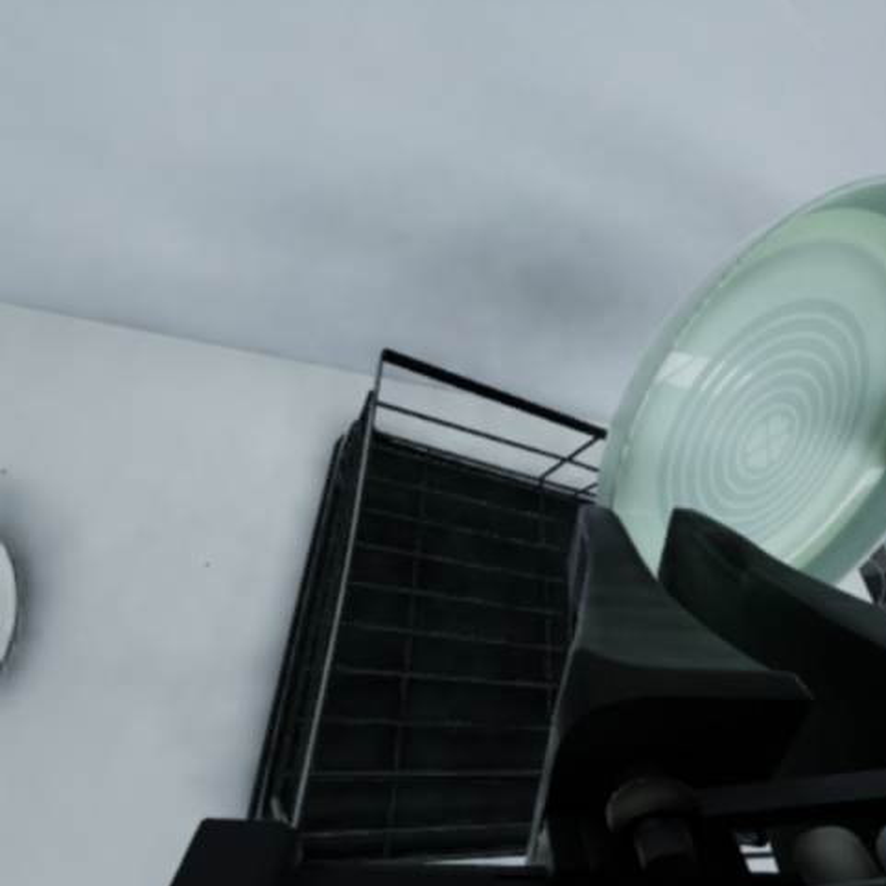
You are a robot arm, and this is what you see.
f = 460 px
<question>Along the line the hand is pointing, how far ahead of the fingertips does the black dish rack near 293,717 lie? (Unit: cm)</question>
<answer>I'd say 8.5 cm.</answer>
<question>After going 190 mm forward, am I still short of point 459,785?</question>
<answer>No.</answer>
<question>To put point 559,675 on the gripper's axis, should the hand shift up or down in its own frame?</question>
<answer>For pointing at point 559,675, the required vertical shift in the gripper's own frame is down.</answer>
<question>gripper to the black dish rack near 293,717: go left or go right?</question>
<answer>From what I can see, left.</answer>
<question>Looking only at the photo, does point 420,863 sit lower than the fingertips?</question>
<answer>Yes.</answer>
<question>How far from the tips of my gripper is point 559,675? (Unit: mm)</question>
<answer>I'd put it at 318 mm.</answer>
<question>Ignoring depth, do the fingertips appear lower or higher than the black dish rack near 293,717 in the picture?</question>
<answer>The fingertips are higher in the picture.</answer>
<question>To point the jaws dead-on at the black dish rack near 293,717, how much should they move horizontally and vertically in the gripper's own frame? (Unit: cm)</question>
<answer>Move the gripper 14.9 cm to the left and 18.7 cm down.</answer>
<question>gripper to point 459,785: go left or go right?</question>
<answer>Should be left.</answer>
